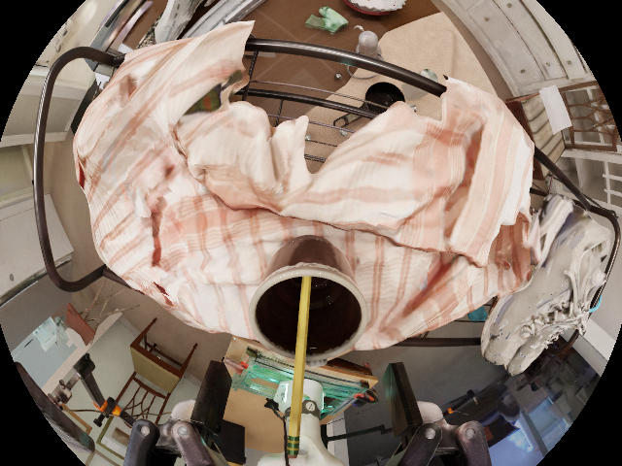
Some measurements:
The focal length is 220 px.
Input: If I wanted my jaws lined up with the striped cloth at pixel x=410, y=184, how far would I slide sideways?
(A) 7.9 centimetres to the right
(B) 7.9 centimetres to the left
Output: A
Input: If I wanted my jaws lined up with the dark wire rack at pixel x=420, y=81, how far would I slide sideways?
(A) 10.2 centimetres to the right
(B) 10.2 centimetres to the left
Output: A
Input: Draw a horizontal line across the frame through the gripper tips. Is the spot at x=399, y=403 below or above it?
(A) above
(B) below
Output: B
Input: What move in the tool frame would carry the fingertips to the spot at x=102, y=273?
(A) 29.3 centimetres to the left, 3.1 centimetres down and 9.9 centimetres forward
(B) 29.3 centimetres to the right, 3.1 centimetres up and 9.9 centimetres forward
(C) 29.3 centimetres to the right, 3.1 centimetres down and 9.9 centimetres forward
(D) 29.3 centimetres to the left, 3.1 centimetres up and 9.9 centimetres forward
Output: A
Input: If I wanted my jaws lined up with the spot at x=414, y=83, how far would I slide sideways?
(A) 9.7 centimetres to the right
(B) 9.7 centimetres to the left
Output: A
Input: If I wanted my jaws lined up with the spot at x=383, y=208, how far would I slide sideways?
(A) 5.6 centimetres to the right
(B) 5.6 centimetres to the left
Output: A
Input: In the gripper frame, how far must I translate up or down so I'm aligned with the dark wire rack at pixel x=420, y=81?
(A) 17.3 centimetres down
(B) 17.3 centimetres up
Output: B
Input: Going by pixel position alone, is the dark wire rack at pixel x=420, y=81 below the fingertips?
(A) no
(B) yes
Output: A
